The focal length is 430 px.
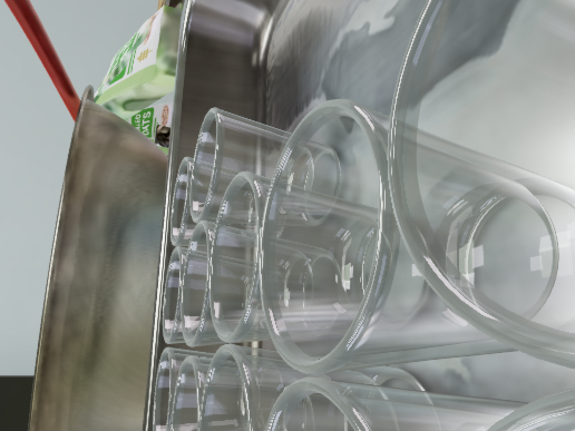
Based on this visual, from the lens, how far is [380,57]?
0.595ft

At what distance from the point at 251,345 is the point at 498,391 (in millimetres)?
180

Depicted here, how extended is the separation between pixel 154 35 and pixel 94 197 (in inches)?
18.32

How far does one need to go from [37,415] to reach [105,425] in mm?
57

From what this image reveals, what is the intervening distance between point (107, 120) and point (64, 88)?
45 mm

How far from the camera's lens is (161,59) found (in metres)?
0.685

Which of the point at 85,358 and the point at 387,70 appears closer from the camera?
the point at 387,70

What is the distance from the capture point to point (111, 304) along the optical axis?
31.5 cm

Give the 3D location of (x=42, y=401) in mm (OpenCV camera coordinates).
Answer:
(-168, 128, 286)

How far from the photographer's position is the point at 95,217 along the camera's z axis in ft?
1.050

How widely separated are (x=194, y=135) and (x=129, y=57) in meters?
0.488

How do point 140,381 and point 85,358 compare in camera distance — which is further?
point 140,381

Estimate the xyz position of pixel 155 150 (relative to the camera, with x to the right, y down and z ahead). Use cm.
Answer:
(-13.6, -6.6, 43.7)

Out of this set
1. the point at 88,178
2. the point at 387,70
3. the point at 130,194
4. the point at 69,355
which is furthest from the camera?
the point at 130,194

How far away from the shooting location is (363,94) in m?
0.190

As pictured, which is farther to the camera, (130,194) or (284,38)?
(130,194)

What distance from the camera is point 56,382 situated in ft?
0.949

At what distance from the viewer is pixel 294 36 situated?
0.918 feet

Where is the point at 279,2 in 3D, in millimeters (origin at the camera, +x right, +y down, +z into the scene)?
(-6, -153, 312)

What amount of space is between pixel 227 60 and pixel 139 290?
0.193 metres

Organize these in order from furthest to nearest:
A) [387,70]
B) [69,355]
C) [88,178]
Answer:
[88,178]
[69,355]
[387,70]

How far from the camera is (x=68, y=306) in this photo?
0.293 m

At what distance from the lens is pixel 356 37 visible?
0.667 ft
